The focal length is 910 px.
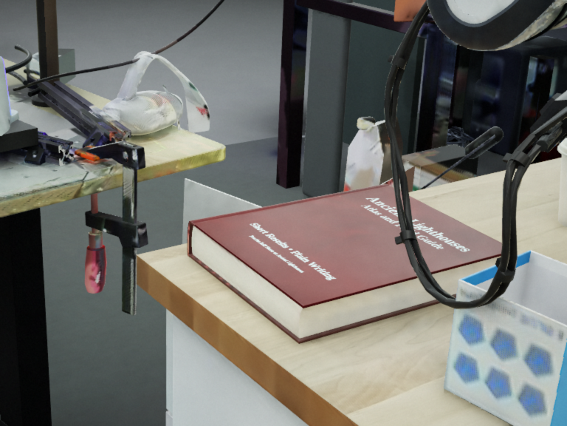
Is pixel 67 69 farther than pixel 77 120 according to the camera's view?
Yes

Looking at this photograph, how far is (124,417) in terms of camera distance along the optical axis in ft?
7.031

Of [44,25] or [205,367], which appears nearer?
[205,367]

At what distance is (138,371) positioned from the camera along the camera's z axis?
91.81 inches

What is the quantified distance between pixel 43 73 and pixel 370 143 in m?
1.001

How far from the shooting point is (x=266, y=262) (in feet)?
2.631

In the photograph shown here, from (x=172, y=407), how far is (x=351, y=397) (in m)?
0.341

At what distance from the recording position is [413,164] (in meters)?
2.355

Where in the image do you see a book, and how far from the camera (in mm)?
[272, 256], 814 mm

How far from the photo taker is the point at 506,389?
0.649 m

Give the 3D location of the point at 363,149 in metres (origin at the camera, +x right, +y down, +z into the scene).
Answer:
(0.198, -0.156, 2.256)

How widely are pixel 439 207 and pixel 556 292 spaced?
36.0 cm

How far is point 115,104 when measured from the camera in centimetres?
128.6

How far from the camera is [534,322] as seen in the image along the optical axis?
2.029 feet

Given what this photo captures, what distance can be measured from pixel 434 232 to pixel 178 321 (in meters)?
0.267

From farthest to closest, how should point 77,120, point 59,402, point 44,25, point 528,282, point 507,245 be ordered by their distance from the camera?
point 59,402
point 44,25
point 77,120
point 528,282
point 507,245

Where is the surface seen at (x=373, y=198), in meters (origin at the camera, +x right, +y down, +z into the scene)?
(0.094, -0.015, 0.959)

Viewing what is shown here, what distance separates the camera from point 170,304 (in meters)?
0.854
